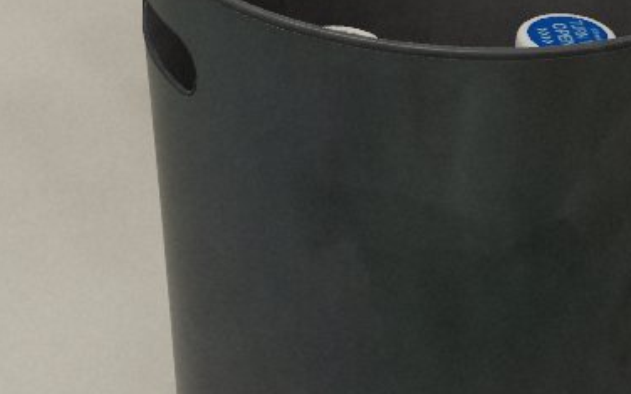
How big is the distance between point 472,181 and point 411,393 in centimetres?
7.7

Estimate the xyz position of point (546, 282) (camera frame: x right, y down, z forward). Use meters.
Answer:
(0.065, 0.024, 0.588)

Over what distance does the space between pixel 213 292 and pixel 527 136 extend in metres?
0.12

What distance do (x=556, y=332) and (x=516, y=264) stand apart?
0.104 ft

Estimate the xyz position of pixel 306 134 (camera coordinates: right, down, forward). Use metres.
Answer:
(-0.002, -0.017, 0.567)

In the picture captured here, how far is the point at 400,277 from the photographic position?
0.58 metres

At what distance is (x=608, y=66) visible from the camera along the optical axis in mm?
549

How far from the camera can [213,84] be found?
580mm

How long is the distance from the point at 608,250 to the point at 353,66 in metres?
0.10

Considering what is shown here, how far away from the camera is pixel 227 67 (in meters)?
0.57

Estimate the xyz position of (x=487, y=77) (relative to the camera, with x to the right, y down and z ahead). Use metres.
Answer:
(0.045, -0.031, 0.543)

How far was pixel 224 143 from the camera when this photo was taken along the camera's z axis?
23.19 inches

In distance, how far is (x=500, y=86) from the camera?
54.5cm

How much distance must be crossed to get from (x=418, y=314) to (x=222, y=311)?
6.8 centimetres

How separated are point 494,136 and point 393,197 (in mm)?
34

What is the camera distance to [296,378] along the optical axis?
619 millimetres

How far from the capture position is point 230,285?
618 millimetres

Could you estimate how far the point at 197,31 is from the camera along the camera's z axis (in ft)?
1.89
